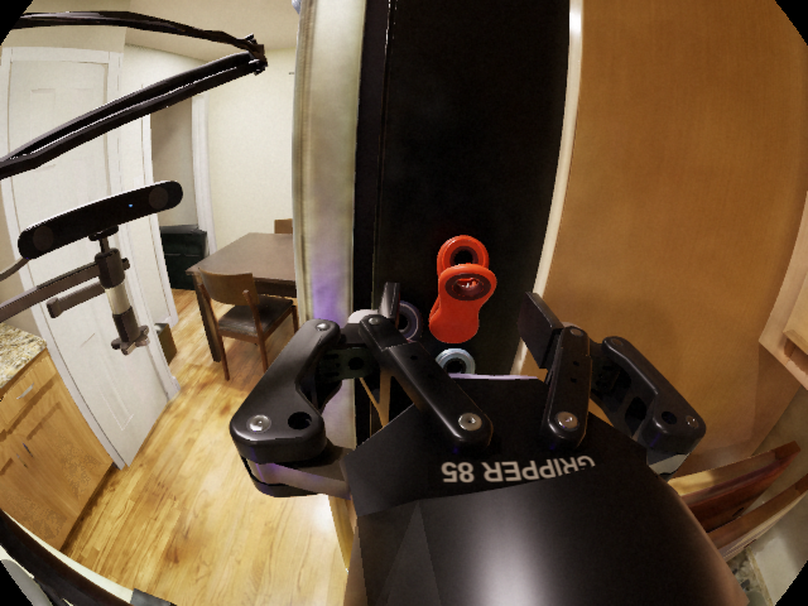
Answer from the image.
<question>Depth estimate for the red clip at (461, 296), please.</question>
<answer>189 mm</answer>
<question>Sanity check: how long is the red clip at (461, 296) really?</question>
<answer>71 mm</answer>
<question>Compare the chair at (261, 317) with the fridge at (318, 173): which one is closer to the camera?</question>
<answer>The fridge</answer>
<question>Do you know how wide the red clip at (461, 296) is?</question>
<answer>31 mm</answer>
